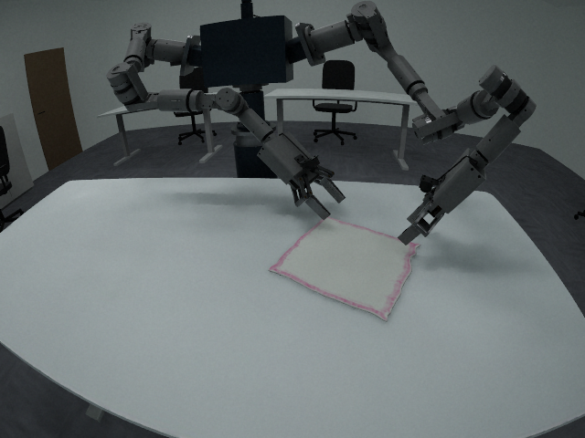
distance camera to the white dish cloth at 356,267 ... 498 mm
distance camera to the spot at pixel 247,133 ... 894 mm
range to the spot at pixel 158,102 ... 584 mm
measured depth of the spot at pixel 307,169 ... 595 mm
